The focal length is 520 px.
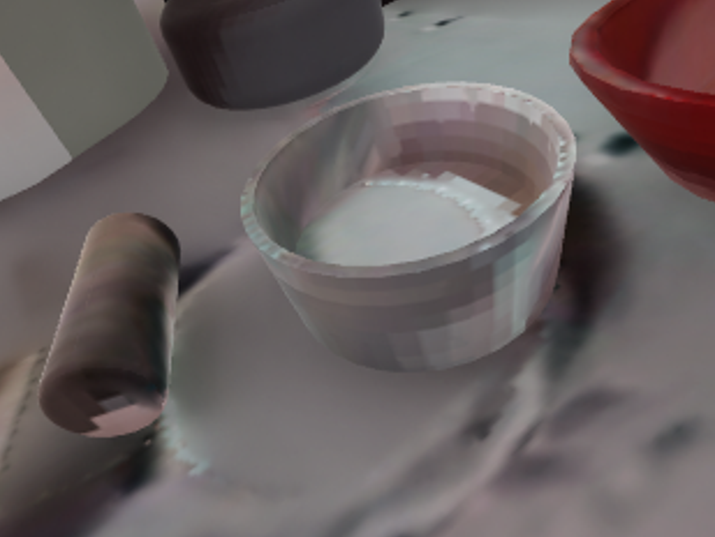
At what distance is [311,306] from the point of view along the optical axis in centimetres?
7.3

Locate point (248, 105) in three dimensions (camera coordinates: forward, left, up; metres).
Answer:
(0.153, 0.032, 0.047)

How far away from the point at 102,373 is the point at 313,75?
10.5 centimetres

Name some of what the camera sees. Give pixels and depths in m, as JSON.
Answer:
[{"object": "short brown cylinder", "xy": [98, 362], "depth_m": 0.071}, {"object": "small round container", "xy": [394, 283], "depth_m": 0.062}]

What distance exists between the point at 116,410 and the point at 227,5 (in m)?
0.109

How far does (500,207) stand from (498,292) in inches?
0.98

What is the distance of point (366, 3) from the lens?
0.150 m

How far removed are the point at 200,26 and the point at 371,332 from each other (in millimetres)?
110

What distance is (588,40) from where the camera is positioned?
0.089 meters

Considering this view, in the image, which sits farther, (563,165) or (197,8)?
(197,8)

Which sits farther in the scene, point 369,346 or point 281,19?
point 281,19

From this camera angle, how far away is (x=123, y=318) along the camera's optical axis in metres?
0.078

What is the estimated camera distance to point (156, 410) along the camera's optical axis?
78 millimetres

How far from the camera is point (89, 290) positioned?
8.2cm

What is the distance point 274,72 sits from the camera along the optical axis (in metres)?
0.145

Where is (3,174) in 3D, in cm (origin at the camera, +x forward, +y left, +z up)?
(15.3, 10.2, 2.7)

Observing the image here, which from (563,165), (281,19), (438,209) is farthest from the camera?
(281,19)

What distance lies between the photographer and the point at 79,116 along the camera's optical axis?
165 millimetres
